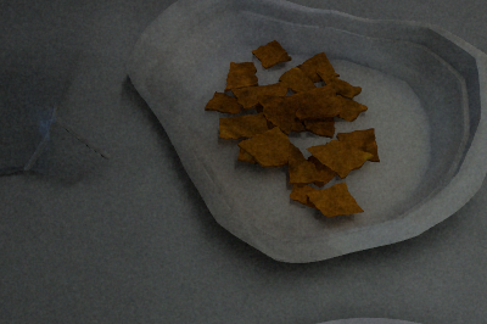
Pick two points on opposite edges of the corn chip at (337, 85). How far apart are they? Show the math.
Physical size ≈ 2.5 cm
Edges: (320, 79), (358, 94)
Size in the image = √((358 - 320)² + (94 - 79)²) = 41 px
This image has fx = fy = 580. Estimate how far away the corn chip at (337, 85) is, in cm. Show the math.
Distance = focal length × physical size / size in the image = 580 × 2.5 / 41 = 35.4 cm
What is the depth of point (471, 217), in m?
0.273
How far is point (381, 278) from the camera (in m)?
0.252
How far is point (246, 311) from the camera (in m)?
0.243
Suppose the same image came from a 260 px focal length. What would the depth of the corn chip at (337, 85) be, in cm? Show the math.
Distance = focal length × physical size / size in the image = 260 × 2.5 / 41 = 15.9 cm
